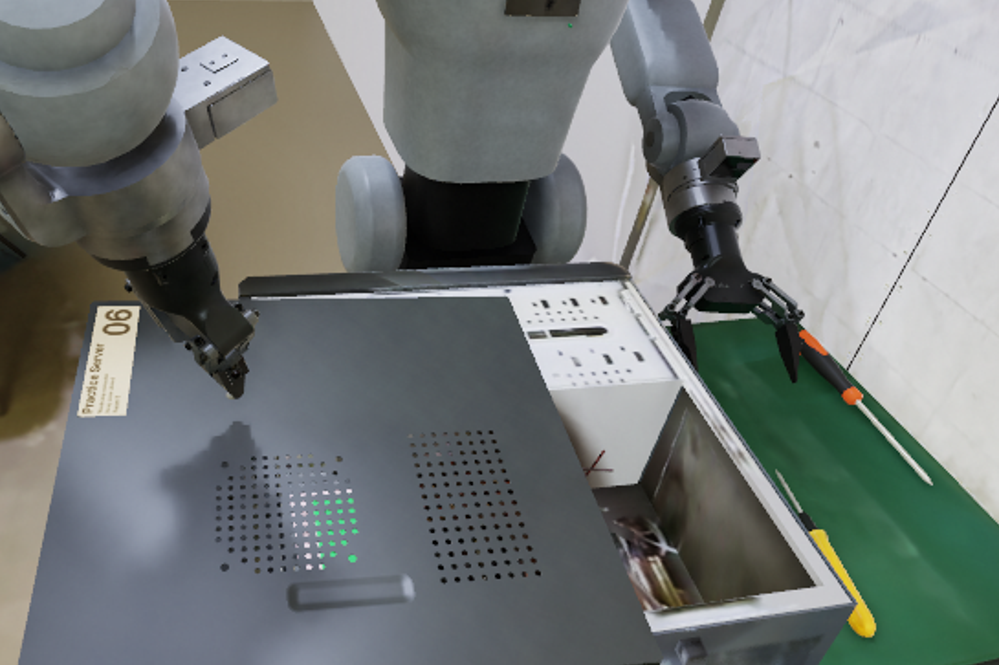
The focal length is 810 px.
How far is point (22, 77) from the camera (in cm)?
30.0
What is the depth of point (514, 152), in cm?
81.8
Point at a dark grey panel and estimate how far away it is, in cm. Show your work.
Location: (121, 557)
Endpoints: (49, 506), (595, 499)
Size in the image = √((595 - 49)² + (506 - 499)²) = 546 px
Real size ≈ 36.2 cm
Distance = focal length × real size / size in the image = 810 × 36.2 / 546 = 53.7 cm
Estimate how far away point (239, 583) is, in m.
0.486
